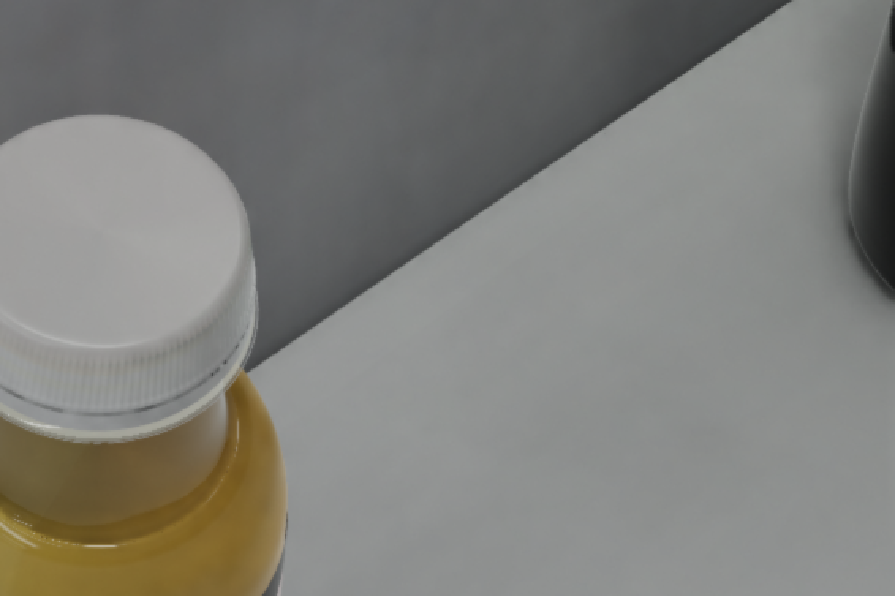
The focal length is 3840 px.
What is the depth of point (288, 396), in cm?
68.7
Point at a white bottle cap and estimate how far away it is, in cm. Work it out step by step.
Position in the image: (135, 258)
Opposite edges: (98, 115), (98, 431)
Size in pixels = 431 - 115 = 316 px
True size ≈ 4.0 cm
Depth = focal length · true size / size in pixels = 3840 · 4.0 / 316 = 48.6 cm
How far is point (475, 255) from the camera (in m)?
0.708
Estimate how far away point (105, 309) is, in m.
0.466
